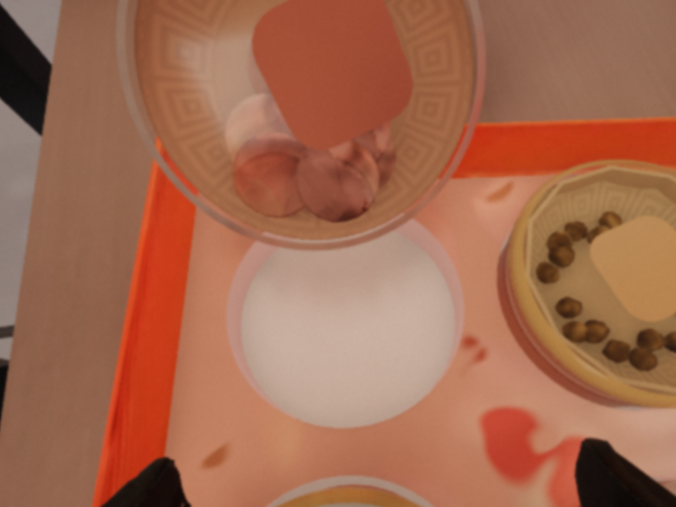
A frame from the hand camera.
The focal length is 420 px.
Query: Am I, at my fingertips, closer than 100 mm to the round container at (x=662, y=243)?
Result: no
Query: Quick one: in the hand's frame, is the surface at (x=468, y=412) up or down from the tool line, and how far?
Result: down: 54 mm
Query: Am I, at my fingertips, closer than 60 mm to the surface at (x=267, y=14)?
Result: no
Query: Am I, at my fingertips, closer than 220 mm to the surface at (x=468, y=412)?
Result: yes
